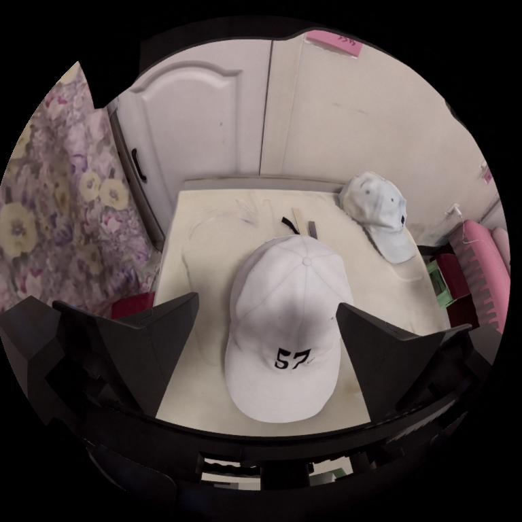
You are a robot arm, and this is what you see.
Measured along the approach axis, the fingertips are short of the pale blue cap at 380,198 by two hundred ninety-two millimetres.
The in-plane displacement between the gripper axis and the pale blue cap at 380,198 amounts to two hundred seventy-nine millimetres to the right and ninety-three millimetres up.
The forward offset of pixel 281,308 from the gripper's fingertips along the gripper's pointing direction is sixty-two millimetres.
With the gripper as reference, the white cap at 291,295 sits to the right.
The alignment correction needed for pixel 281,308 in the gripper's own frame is fifteen millimetres to the right and thirty-nine millimetres down.
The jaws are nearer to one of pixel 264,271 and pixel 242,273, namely pixel 264,271.
